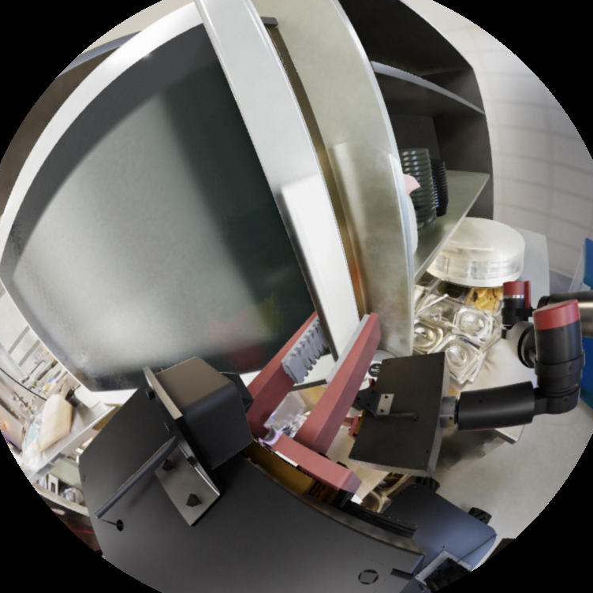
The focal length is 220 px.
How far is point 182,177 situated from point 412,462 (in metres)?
0.271

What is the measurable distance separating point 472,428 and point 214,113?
1.001 feet

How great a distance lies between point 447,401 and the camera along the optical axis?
175 millimetres

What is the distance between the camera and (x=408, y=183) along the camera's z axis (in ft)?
1.311

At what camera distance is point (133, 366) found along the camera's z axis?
172mm

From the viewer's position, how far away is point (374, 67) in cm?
21.8

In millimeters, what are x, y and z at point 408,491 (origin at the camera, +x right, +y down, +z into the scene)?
(498, 867, 638)

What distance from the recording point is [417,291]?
92.8 cm

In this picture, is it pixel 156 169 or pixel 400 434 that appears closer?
pixel 156 169

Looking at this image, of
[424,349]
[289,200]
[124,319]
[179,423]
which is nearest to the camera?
[179,423]

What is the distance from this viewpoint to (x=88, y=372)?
187 millimetres

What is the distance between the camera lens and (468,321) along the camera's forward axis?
71.4 centimetres

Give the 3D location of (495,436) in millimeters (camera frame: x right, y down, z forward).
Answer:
(612, 431, 396)

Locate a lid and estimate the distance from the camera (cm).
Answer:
(470,314), 71.9 cm

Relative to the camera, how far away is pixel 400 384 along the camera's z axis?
229 mm

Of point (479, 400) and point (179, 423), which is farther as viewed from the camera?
point (479, 400)

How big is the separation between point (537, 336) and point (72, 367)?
532mm

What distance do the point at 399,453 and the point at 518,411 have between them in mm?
122
